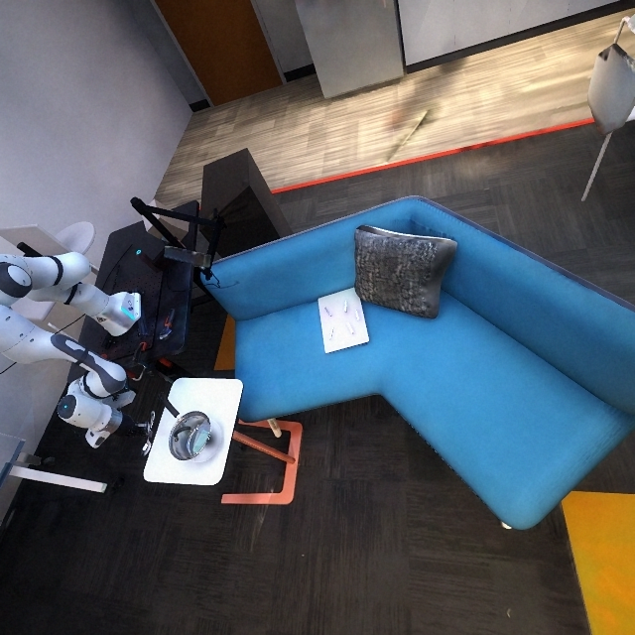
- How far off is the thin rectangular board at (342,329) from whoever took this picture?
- 1.65 metres
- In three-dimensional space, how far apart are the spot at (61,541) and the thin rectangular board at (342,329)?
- 2.03 metres
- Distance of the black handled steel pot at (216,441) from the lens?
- 1.34 metres
